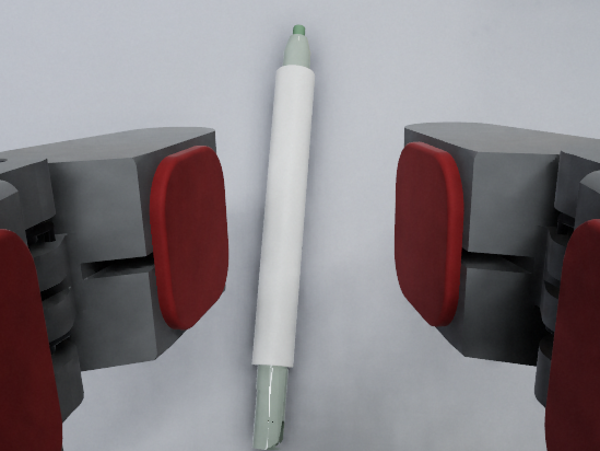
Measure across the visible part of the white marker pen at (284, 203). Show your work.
Physical span ≈ 13.2 cm
Edges: (266, 449), (298, 24)
Apparent span = √((298 - 266)² + (449 - 24)²) = 426 px
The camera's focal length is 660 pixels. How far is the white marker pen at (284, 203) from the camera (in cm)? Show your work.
Distance from the camera = focal length × physical span / apparent span = 660 × 13.2 / 426 = 20.5 cm
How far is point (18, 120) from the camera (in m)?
0.198
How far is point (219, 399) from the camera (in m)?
0.200
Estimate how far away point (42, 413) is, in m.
0.074
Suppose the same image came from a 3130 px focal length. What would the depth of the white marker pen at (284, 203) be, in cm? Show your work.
Distance from the camera = focal length × physical span / apparent span = 3130 × 13.2 / 426 = 97.0 cm
